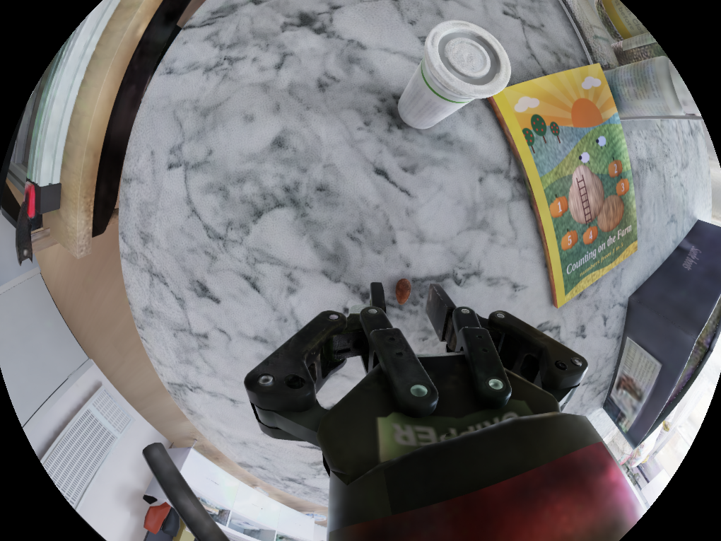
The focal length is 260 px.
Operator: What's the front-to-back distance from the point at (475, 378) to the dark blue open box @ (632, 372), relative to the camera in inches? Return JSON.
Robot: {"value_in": 4.9}
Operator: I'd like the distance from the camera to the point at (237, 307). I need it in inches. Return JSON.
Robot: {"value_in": 7.5}
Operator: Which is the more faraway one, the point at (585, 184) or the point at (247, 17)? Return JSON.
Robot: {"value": "point at (585, 184)"}
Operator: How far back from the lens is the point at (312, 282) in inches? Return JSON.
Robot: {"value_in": 7.3}
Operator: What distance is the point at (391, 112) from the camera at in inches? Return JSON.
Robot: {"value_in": 5.7}
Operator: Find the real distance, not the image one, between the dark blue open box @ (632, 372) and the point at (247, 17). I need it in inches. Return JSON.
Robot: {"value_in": 23.0}
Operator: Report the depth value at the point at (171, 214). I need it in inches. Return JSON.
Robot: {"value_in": 6.5}
